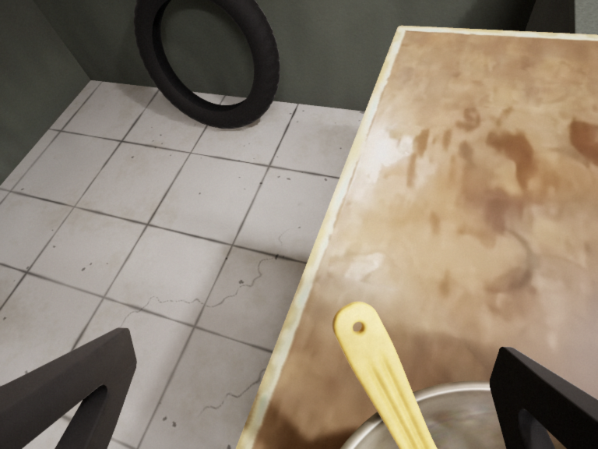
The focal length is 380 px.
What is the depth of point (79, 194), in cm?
136.1
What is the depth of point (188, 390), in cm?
95.0
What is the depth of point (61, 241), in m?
1.261
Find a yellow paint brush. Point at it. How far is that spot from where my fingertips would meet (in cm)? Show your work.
Where the fingertips would meet: at (309, 354), depth ≈ 10.6 cm
Yellow paint brush: at (396, 410), depth ≈ 17.8 cm
Ahead = object depth - fingertip depth = 17.8 - 10.6 = 7.2 cm
Right of the fingertips ≈ 4.2 cm
Down from the fingertips ≈ 5.0 cm
Straight-line distance = √(ahead² + right² + down²) = √(7.2² + 4.2² + 5.0²) = 9.7 cm
